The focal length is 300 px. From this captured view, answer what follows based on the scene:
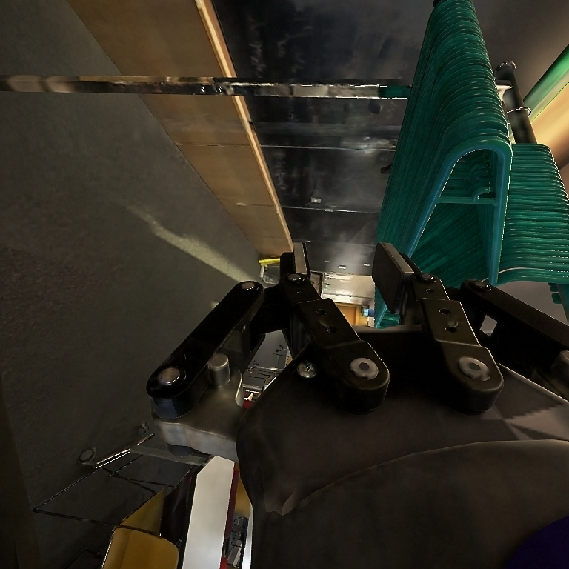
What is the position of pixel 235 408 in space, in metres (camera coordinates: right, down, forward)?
(-0.013, 0.032, 0.078)

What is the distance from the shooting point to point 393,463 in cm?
4.0

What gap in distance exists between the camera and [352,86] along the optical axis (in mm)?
590

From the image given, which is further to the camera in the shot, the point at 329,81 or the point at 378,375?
the point at 329,81

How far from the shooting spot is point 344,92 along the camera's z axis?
0.603 metres

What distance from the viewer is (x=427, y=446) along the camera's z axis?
0.062 meters

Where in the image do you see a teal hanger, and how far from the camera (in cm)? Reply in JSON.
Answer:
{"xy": [433, 196], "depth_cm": 26.5}

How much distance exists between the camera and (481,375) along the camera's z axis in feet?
0.220

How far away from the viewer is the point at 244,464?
0.064m

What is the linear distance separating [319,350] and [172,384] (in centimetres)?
3.8

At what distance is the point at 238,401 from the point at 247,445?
0.068 ft

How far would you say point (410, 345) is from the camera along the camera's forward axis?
0.089 meters

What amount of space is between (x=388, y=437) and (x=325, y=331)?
0.098 ft

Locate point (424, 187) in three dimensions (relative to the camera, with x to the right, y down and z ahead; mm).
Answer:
(139, -95, 296)

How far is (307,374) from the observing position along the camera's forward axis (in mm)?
79

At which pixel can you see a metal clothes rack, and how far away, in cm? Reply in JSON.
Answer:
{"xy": [204, 87], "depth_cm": 63.7}

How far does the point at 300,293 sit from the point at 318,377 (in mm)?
41

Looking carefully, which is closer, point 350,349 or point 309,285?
point 350,349

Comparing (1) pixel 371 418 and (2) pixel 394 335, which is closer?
(1) pixel 371 418
